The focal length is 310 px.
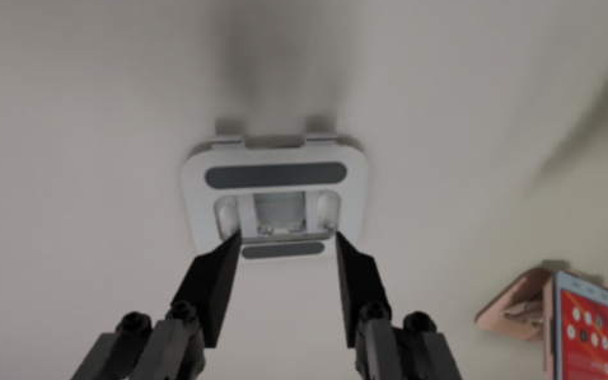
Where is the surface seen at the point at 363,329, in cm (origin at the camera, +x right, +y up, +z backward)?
(1.8, -4.3, -9.5)

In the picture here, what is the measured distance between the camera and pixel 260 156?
0.242 m

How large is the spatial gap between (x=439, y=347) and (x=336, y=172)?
18.7 centimetres

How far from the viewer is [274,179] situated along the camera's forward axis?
9.98 inches

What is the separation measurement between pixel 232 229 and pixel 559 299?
36.2cm

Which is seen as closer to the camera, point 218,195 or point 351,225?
point 218,195

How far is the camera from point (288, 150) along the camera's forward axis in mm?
241

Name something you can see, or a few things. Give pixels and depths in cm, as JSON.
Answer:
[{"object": "white tablet stand", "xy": [294, 184], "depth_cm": 25.8}]

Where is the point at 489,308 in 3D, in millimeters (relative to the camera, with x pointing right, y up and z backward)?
(238, -152, -399)

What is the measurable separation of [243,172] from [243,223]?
0.178ft

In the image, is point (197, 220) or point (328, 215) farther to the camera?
point (328, 215)

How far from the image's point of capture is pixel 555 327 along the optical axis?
33.3 cm

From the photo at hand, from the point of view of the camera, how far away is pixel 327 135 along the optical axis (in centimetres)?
22.6

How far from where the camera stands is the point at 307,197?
0.892 feet

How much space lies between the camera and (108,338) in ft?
0.259

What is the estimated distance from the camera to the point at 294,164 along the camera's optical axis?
0.248 metres

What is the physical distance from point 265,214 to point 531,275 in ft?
1.089
